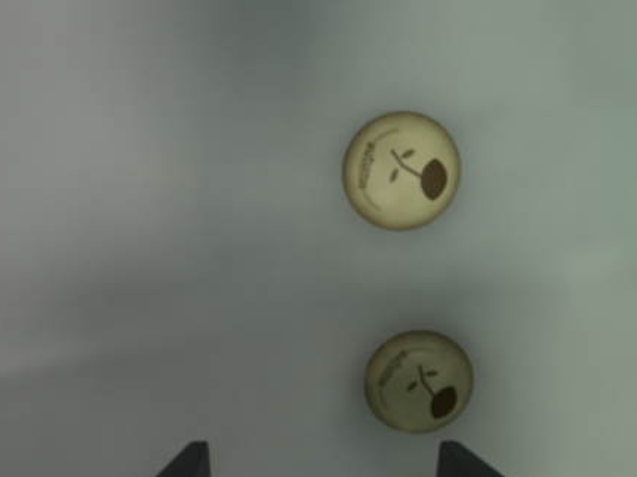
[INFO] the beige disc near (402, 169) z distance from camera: 15 cm
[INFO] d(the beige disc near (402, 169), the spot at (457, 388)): 5 cm
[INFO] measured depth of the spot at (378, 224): 15 cm
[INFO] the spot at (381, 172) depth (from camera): 15 cm
